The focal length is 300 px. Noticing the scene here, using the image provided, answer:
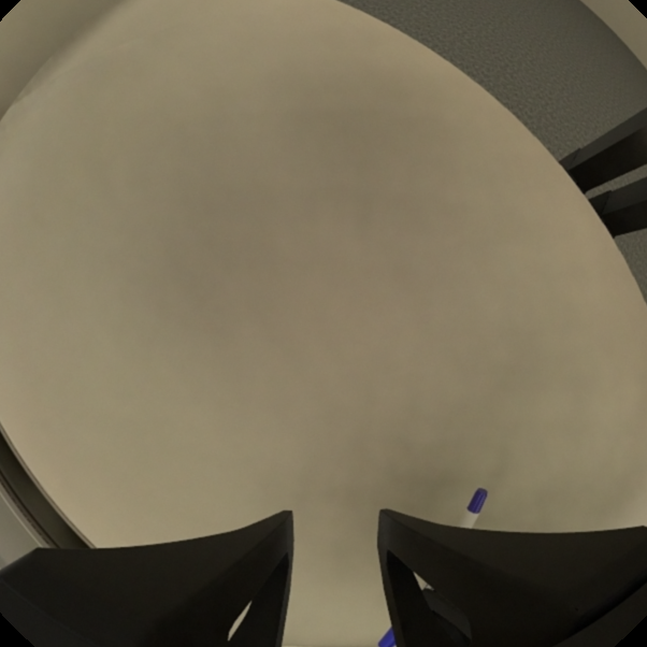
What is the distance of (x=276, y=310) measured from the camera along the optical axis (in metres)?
0.19

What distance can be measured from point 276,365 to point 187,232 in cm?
11.1

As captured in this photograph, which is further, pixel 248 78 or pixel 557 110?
pixel 557 110

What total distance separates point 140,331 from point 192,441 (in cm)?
8.9

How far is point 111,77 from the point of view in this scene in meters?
0.18

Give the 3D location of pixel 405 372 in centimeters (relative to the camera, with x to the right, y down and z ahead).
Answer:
(5.4, 3.2, 19.2)

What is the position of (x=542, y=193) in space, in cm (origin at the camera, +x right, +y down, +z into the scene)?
(17.9, -10.5, 18.6)

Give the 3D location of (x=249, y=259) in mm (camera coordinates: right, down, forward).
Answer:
(-48, -42, 190)

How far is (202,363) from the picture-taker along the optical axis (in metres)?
0.19

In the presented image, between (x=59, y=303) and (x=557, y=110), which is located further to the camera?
(x=557, y=110)

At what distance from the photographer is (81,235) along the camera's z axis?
0.627 ft

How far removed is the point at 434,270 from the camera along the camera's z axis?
189 millimetres

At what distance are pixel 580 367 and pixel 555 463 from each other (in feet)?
0.29

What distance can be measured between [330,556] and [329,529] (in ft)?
0.11

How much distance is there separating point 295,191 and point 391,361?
12.9 cm

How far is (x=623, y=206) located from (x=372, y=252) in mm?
447

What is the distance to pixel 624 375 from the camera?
0.19 meters

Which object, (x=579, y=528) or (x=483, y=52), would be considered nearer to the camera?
(x=579, y=528)

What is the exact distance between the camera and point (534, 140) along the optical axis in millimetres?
183

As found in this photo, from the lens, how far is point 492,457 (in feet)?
0.64

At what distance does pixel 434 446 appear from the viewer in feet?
0.64
